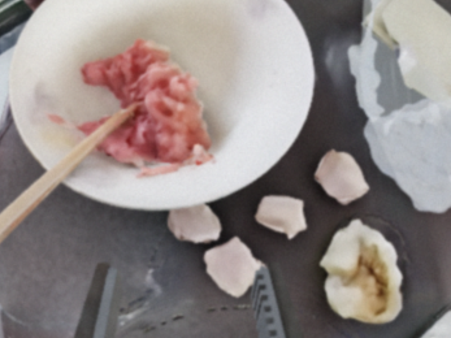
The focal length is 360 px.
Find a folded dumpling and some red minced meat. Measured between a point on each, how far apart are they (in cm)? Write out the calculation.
Folded dumpling: pixel (198, 220), depth ~ 20.0 cm
Red minced meat: pixel (139, 86), depth ~ 22.0 cm
Offset across the image ~ 8.8 cm
Depth offset = 22.0 - 20.0 = 2.0 cm
Total distance = sqrt(offset across the image**2 + depth offset**2) = sqrt(8.8**2 + 2.0**2) = 9.0 cm
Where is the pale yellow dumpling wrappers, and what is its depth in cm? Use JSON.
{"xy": [424, 50], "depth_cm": 23.9}
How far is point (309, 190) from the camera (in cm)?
22.3
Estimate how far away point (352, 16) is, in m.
0.274
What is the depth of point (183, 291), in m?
0.202
